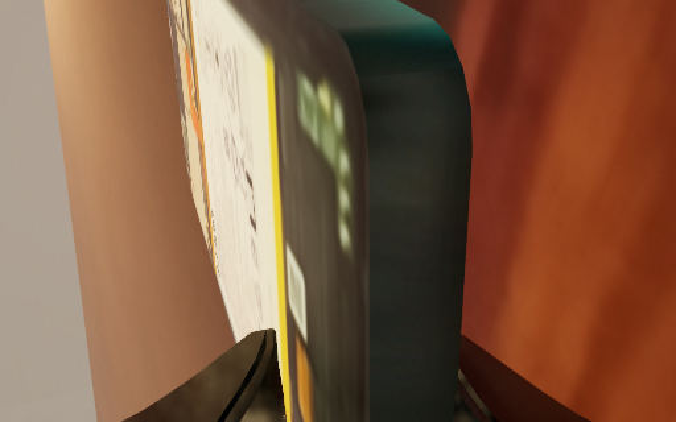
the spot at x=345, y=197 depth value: 6.9 centimetres.
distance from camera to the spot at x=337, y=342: 8.0 centimetres.
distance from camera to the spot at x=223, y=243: 18.0 centimetres.
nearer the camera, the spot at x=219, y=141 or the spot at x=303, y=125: The spot at x=303, y=125.
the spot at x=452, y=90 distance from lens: 6.2 centimetres.
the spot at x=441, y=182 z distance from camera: 6.3 centimetres.
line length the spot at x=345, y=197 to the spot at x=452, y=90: 1.4 centimetres.
